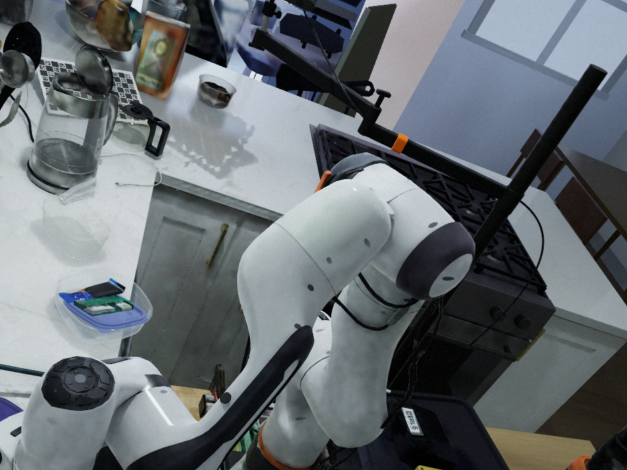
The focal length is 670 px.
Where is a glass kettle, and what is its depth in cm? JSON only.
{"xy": [54, 158], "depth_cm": 147.6}
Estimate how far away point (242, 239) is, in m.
1.948
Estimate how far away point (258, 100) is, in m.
2.418
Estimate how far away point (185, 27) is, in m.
2.085
